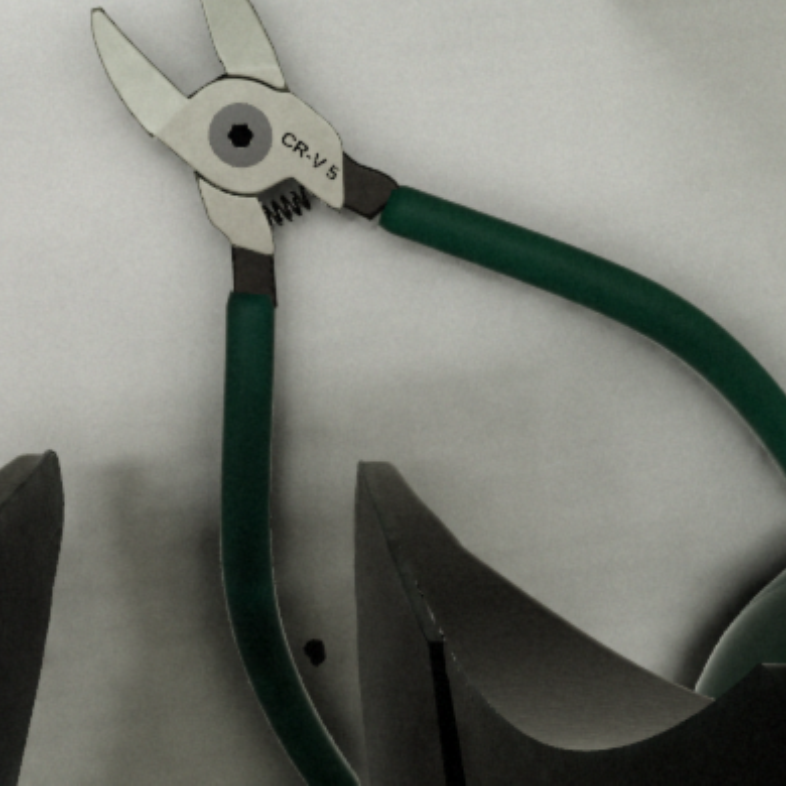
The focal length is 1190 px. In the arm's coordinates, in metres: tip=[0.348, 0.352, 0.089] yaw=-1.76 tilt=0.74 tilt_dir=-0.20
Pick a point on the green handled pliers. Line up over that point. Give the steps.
Green handled pliers: at (258, 138)
Spot straight below the gripper: (207, 394)
Error right in the picture ≈ 0.007 m
Error up in the picture ≈ 0.037 m
Picture right, in the arm's axes = (cos(yaw), sin(yaw)) = (cos(-1.76), sin(-1.76)) = (-0.188, -0.982)
Picture up, in the arm's axes = (-sin(yaw), cos(yaw)) = (0.982, -0.188)
Move = error right × picture right + error up × picture up = 0.007 × (-0.188, -0.982) + 0.037 × (0.982, -0.188) = (0.035, -0.014) m
Target = tip + move = (0.348, 0.352) + (0.035, -0.014) = (0.383, 0.338) m
Length of the move = √(0.035² + (-0.014)²) = 0.038 m
Already lined up (within 0.02 m)? 0.038 ≥ 0.02, so no
